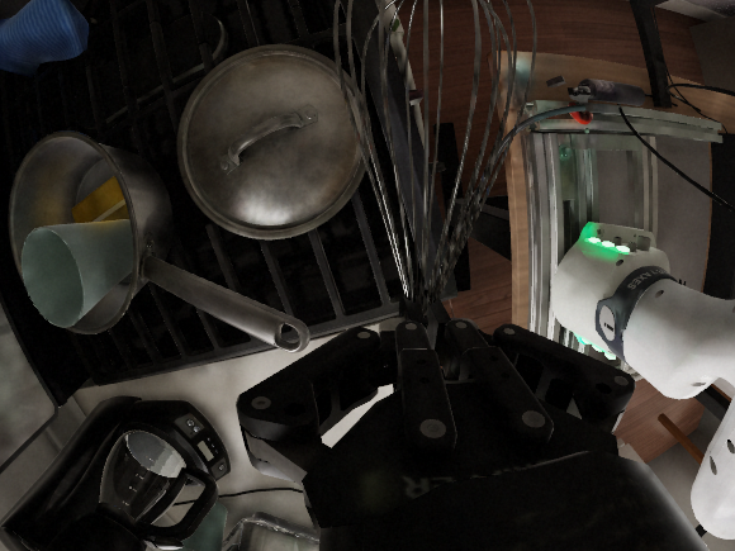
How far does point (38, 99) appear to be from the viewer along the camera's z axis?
0.251 m

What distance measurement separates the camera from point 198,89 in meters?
0.270

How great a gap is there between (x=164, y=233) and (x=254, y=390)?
0.896 feet

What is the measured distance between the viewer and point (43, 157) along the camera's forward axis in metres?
0.209

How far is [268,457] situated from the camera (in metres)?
0.082

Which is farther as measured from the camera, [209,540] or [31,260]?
[209,540]

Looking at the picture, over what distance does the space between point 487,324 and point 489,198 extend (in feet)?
1.881

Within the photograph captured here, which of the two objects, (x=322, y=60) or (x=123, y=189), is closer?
(x=123, y=189)

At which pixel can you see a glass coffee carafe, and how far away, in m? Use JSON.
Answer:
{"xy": [141, 480], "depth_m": 0.323}

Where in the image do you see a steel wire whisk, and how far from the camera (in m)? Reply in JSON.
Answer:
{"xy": [398, 257], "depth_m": 0.141}

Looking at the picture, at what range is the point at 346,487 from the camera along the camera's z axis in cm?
6.1

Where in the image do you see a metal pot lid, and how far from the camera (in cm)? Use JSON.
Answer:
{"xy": [278, 122], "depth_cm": 24.9}

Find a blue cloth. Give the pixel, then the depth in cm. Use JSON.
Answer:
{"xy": [71, 38], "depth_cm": 20.1}

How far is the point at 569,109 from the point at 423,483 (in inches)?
17.54

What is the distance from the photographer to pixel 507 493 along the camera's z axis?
0.117 ft

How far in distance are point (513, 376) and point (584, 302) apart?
0.353 metres

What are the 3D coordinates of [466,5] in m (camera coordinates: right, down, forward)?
(0.403, -1.073, 1.013)

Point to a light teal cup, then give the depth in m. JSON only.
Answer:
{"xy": [95, 262], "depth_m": 0.216}

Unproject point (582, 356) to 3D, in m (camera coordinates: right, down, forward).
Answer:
(0.076, 0.028, 0.102)

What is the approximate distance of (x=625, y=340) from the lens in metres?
0.286

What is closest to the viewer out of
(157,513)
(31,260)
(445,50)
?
(31,260)

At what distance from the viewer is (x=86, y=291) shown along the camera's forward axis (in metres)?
0.203

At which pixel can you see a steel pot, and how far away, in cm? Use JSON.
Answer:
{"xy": [53, 184], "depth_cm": 24.9}
